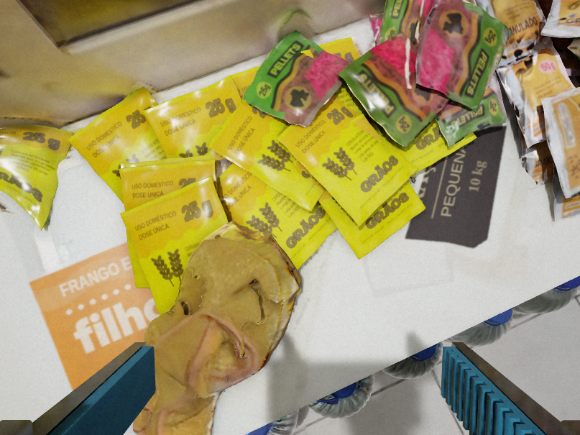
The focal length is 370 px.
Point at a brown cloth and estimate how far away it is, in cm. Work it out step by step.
Position in the image: (241, 326)
Opposite edges: (162, 314), (257, 371)
Size in the image = sqrt((257 - 162)**2 + (371 - 314)**2) = 111 px
True size ~ 9.1 cm
Depth = focal length * true size / size in the image = 370 * 9.1 / 111 = 30.3 cm
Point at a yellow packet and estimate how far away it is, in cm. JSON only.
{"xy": [346, 157], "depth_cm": 31.5}
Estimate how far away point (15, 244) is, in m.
0.311
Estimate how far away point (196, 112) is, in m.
0.315
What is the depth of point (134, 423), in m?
0.301
